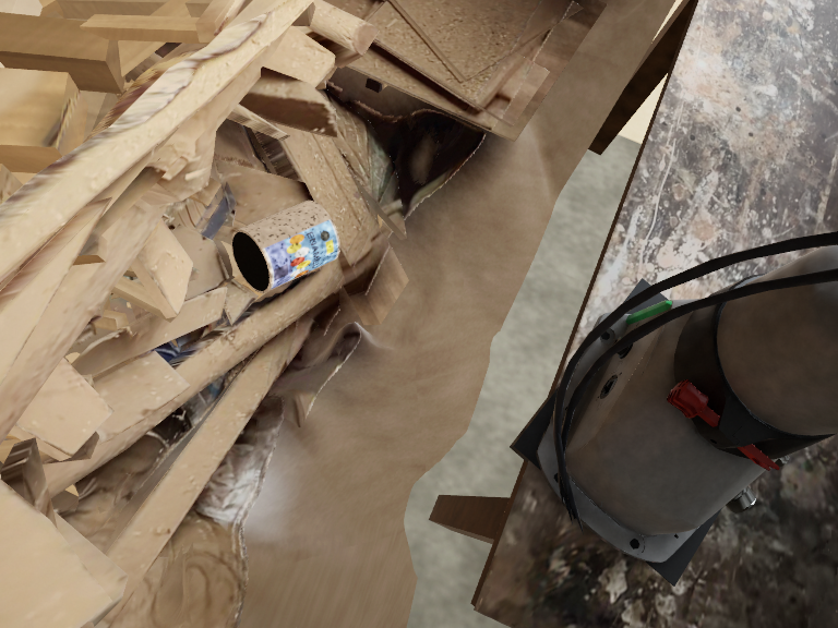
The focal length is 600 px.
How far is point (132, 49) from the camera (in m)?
0.60
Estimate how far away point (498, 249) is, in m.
1.14
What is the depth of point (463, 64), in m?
0.97
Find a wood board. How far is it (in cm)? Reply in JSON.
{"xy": [385, 67], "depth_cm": 98.2}
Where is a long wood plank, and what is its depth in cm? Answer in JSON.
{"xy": [156, 121], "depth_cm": 47.1}
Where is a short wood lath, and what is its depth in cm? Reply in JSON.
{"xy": [202, 304], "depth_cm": 83.6}
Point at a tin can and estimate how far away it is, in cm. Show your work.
Location: (290, 252)
Edge pixels: (238, 267), (333, 223)
Size in the image = √((333 - 238)² + (267 - 223)²) = 105 px
True size ≈ 15.6 cm
Distance from the camera = focal length × true size / size in the image = 600 × 15.6 / 105 = 89.1 cm
